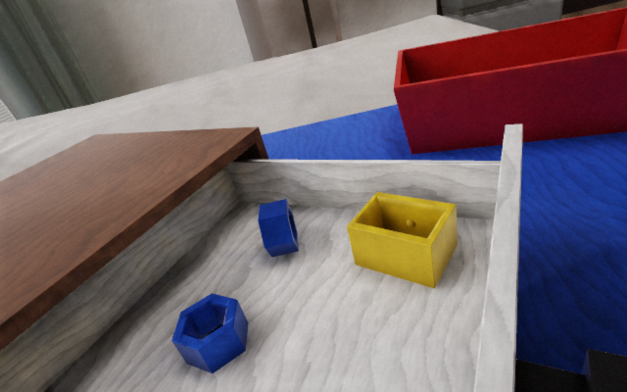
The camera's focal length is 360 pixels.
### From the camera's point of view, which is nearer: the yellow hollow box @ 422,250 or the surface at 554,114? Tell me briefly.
The yellow hollow box @ 422,250 is nearer the lens.

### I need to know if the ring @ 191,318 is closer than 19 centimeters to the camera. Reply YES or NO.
YES.

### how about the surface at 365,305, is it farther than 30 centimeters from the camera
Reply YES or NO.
NO.

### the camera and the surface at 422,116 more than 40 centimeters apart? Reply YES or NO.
NO.

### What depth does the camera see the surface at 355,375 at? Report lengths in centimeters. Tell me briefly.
The camera is 10.2 centimeters from the surface at 355,375.

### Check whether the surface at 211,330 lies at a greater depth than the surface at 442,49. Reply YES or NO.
NO.

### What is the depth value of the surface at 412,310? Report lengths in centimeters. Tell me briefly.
11.6 centimeters from the camera.

